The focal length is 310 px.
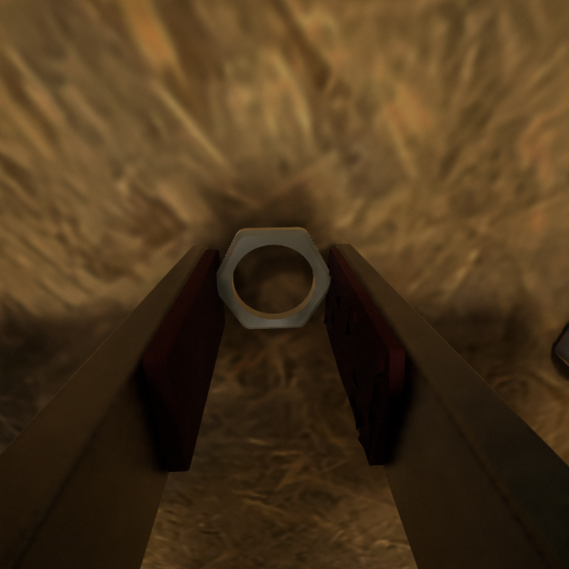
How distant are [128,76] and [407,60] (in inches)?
2.54

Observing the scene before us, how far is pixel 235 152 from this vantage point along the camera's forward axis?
7.9cm

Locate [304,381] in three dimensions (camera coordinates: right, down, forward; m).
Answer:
(0.007, 0.035, 0.111)

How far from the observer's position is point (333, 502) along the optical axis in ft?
0.464

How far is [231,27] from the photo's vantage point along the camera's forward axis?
0.225 ft

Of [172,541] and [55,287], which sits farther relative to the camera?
[172,541]

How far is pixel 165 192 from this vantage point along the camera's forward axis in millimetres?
82

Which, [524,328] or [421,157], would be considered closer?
[421,157]

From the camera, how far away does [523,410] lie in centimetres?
12.3

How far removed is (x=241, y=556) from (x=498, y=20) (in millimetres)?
225

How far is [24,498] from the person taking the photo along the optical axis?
0.86 inches

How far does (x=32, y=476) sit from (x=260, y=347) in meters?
0.082

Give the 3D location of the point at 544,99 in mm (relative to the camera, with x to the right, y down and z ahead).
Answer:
(65, -46, 77)

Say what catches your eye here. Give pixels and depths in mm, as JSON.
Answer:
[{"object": "silver lock nut", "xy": [308, 250], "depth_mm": 70}]

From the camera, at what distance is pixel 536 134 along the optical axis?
0.081 metres

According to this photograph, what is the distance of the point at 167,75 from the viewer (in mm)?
71

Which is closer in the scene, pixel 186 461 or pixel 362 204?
pixel 186 461

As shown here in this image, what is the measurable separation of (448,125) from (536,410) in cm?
11.6
